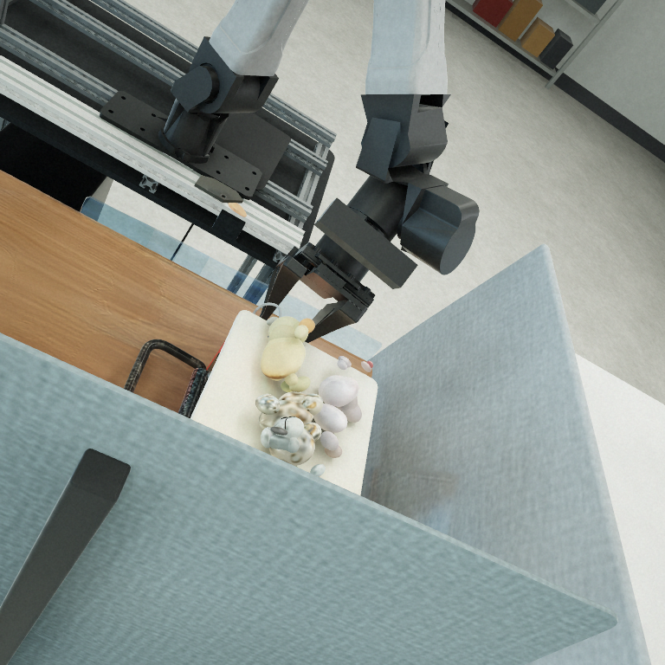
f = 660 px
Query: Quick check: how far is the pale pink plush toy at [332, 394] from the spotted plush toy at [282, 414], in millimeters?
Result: 60mm
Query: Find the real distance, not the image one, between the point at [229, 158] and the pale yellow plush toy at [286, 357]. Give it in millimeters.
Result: 402mm
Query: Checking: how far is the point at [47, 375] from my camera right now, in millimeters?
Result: 253mm
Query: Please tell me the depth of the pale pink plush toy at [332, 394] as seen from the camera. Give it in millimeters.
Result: 549mm
